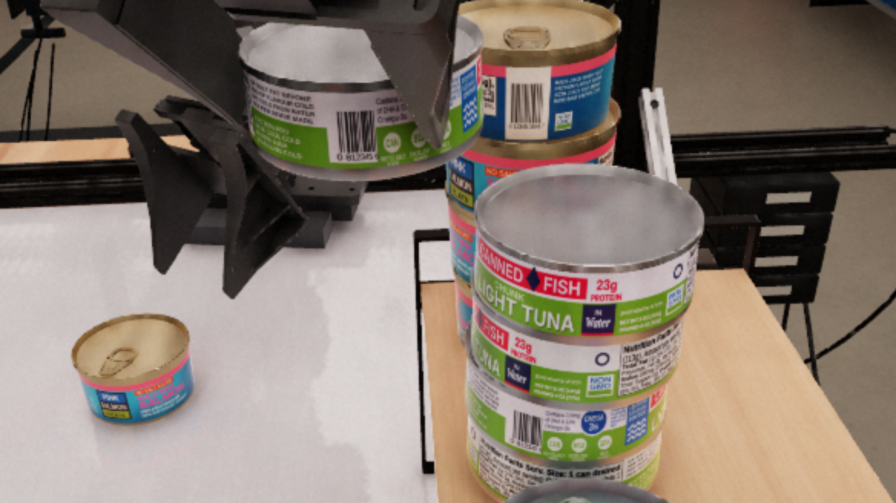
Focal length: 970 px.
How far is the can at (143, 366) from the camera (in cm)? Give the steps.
Physical span ≈ 7.8 cm
Edges: (80, 383), (190, 355)
Span in the image = √((190 - 80)² + (383 - 355)²) = 114 px
Depth = focal length · physical span / span in the image = 970 · 7.8 / 114 = 66.4 cm
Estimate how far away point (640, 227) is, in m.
0.36
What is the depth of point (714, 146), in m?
1.07
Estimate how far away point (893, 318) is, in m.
2.25
